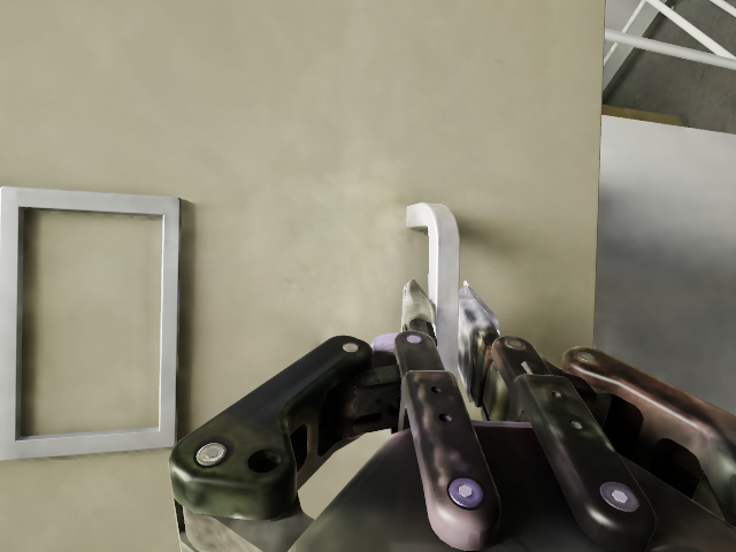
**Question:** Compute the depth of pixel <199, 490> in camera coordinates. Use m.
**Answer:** Estimated at 0.077 m.

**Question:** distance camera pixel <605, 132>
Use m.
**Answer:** Maybe 0.759 m.

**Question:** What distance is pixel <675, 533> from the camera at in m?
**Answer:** The depth is 0.075 m.

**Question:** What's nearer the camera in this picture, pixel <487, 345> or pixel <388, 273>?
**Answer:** That would be pixel <487, 345>.

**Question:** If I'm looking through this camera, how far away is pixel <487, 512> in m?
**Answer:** Approximately 0.070 m.

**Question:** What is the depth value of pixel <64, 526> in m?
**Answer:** 0.152 m from the camera.

